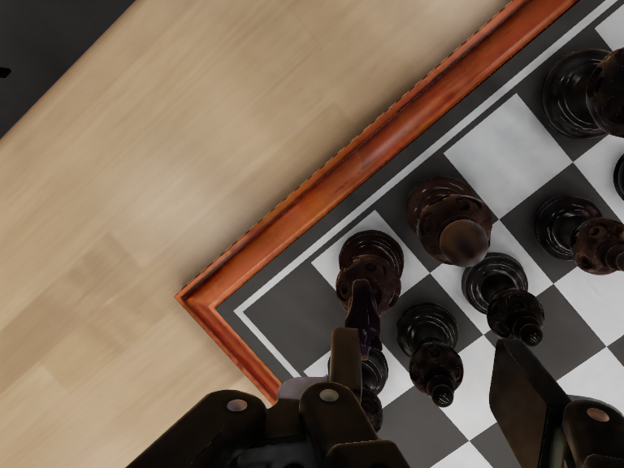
Operator: From the wrist camera view, is the dark pawn at x=435, y=347 on the gripper's left side? (Y/N)
Robot: N
Operator: Gripper needs to face pixel x=236, y=37. What's the shift across and up/down?
Robot: Depth aside, aligning with pixel x=236, y=37 needs a move of 7.2 cm to the left and 9.9 cm up.
Operator: by how far is pixel x=16, y=460 above or below the gripper axis in the wrist cam image
Robot: In tool coordinates, the vertical delta from the gripper's pointing axis to pixel x=16, y=460 is 13.6 cm down.
Operator: how far left-right is the black pawn at x=510, y=313 relative to the hand
Robot: The lateral move that lines the hand up with the black pawn at x=510, y=313 is 4.1 cm to the right.
